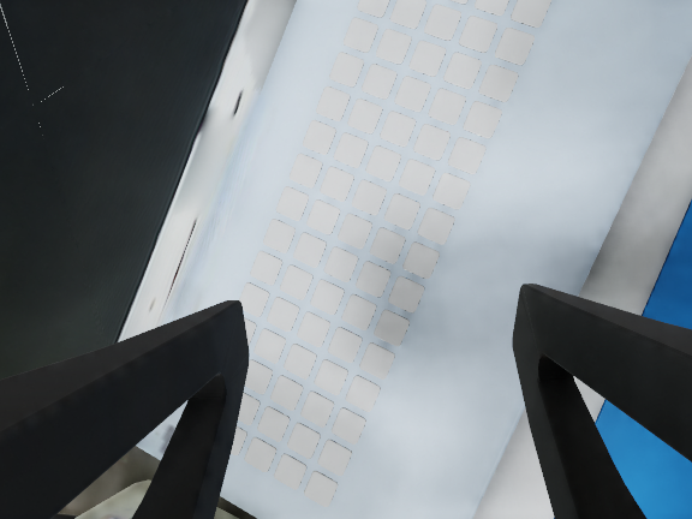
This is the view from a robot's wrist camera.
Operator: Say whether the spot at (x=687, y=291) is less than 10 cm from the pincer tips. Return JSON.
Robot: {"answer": false}
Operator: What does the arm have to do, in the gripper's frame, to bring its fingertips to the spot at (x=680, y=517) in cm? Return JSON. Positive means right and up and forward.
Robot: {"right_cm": 14.5, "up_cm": -16.1, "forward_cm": 7.1}
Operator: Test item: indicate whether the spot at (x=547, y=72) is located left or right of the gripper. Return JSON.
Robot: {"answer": "right"}
